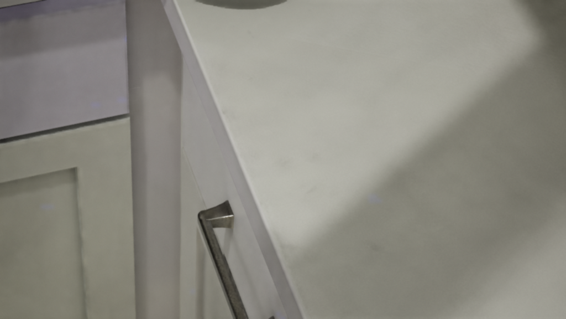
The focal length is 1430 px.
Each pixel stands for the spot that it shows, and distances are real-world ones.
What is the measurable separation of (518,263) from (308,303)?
16.3 centimetres

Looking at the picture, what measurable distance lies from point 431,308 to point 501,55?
0.274 m

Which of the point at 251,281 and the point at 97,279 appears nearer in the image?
the point at 251,281

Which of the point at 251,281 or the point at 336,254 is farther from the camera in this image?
the point at 251,281

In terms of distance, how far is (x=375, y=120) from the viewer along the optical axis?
1156mm

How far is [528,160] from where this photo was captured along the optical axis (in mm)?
1138

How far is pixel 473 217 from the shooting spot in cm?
109.6

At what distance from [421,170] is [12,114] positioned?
47.2 cm

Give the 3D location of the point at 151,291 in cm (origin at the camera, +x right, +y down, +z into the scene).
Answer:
(-15.9, 15.9, 174.0)

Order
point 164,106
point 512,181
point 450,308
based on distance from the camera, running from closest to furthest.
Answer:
point 450,308, point 512,181, point 164,106

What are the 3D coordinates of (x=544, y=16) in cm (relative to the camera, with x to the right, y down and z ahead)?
(22.8, -12.5, 124.9)

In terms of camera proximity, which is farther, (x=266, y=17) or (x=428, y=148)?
(x=266, y=17)

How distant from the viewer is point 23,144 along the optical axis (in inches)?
56.82

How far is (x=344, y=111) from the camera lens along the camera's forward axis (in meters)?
1.161

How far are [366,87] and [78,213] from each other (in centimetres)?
49.9

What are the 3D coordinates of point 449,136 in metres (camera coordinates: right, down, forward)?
(0.133, -0.018, 1.150)

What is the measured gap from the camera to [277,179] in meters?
1.110

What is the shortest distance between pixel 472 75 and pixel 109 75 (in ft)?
1.286

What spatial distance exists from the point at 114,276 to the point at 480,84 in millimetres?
625

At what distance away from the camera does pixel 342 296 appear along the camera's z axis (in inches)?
40.98

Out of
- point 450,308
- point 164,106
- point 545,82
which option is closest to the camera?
point 450,308

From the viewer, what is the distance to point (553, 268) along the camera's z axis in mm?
1069

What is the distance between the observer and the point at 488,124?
1.161 meters
